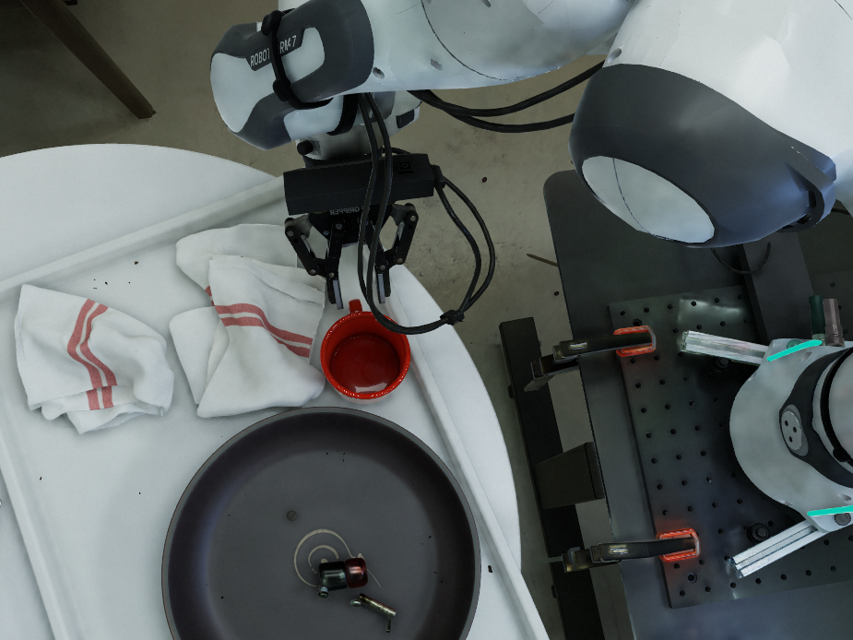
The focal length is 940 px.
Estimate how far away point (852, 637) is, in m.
0.913
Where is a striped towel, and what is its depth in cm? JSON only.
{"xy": [260, 302], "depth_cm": 101.2}
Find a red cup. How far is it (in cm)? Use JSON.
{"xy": [369, 373], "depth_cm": 103.2}
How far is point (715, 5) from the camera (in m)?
0.403
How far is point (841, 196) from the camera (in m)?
0.442
